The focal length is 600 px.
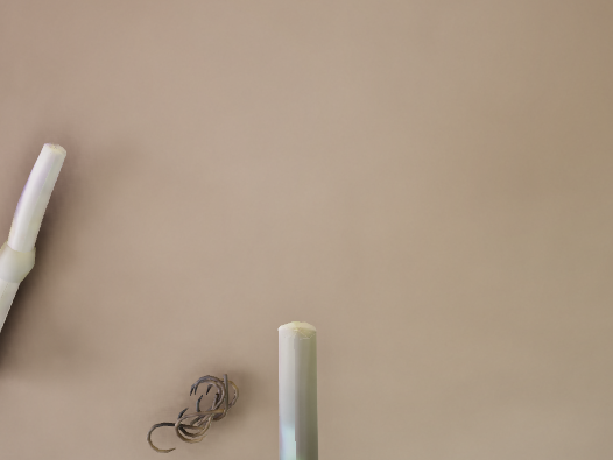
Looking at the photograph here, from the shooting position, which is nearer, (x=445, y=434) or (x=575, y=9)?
(x=575, y=9)

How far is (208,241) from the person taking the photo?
0.151 meters

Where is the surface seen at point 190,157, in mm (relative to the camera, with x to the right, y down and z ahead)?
(-27, -17, 145)

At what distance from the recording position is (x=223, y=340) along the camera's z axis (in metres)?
0.159

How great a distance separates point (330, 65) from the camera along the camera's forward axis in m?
0.136

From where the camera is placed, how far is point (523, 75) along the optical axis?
0.134 m

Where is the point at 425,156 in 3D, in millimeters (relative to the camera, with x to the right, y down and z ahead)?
(28, -17, 141)

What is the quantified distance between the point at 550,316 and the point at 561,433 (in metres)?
0.037

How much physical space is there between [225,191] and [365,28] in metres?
0.049

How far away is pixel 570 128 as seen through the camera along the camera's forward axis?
13.7cm

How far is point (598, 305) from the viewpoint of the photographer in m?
0.149

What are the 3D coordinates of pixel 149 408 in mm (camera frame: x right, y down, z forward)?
(-44, 50, 168)

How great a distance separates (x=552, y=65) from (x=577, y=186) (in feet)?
0.095

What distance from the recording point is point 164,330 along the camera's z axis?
16.0 centimetres

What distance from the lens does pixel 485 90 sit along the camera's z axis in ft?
0.444

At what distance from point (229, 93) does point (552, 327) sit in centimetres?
10.0

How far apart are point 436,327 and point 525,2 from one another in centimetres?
7.9

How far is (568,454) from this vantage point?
0.164 meters

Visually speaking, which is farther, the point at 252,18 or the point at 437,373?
the point at 437,373

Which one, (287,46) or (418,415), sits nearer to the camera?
(287,46)
